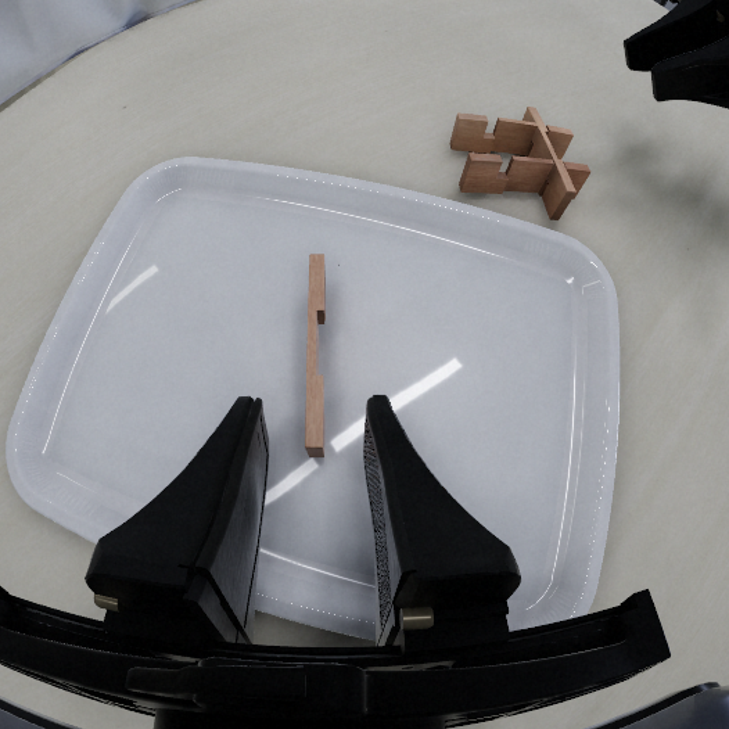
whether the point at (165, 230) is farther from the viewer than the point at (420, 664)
yep
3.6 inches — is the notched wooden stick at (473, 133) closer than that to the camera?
nope
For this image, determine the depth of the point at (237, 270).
~7.2 inches
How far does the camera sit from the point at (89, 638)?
~2.7 inches
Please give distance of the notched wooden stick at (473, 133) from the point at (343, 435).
~7.2 inches
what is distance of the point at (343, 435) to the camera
~6.3 inches
